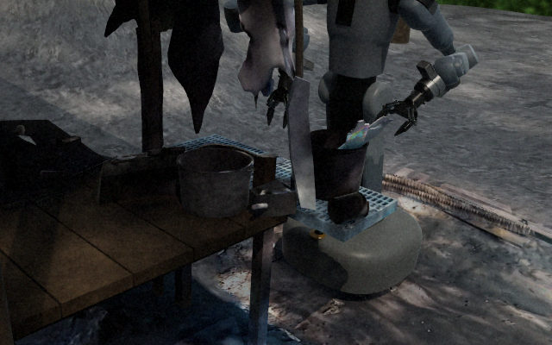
### Identify whichever of the spot at pixel (x=135, y=228) and the spot at pixel (x=414, y=197) lies farther from the camera.
The spot at pixel (x=414, y=197).

### distance from camera to the spot at pixel (x=148, y=137), in feet? Roughly is fine.
7 feet.

### dist the dark grey pot at (x=219, y=188) to the spot at pixel (x=18, y=205), in feet? Roughly is fine.
2 feet.

